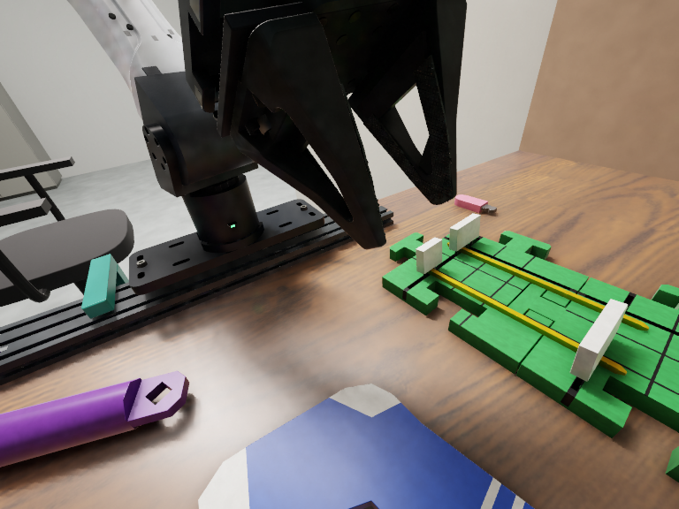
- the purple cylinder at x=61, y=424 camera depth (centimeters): 18
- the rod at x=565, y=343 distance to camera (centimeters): 20
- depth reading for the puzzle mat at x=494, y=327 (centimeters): 22
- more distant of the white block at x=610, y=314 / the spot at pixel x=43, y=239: spot at pixel x=43, y=239
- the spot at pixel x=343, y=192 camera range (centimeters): 11
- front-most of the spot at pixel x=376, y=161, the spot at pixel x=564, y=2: spot at pixel x=564, y=2
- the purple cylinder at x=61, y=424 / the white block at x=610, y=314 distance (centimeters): 35
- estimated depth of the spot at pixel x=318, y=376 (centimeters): 22
